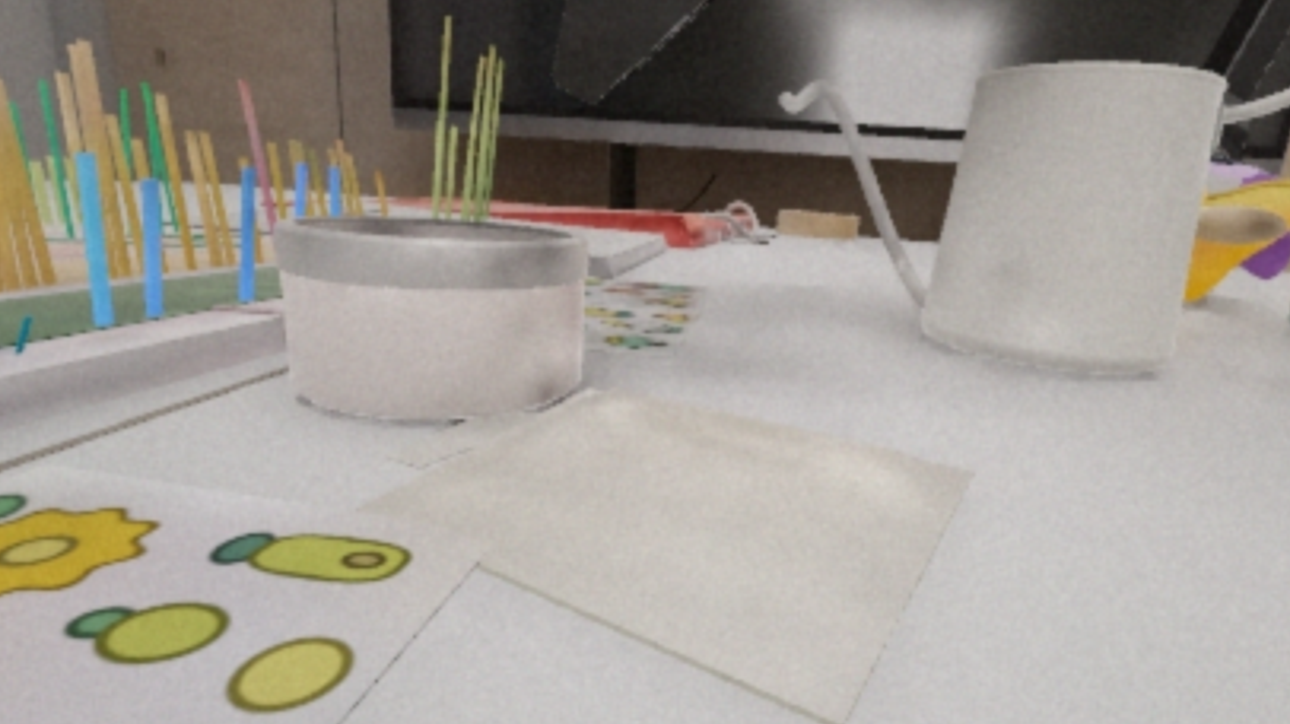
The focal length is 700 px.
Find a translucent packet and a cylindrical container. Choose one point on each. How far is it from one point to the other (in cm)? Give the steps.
Translucent packet: at (830, 579), depth ≈ 8.2 cm
Cylindrical container: at (1116, 166), depth ≈ 20.0 cm
Difference across the image ≈ 13.2 cm
Depth difference = 20.0 − 8.2 = 11.8 cm
Total distance = √(difference across the image² + depth difference²) = √(13.2² + 11.8²) = 17.7 cm
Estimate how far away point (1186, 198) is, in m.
0.21
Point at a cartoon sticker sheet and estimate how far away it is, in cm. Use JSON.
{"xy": [640, 328], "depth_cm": 22.2}
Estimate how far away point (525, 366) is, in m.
0.14
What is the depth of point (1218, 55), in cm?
65.3
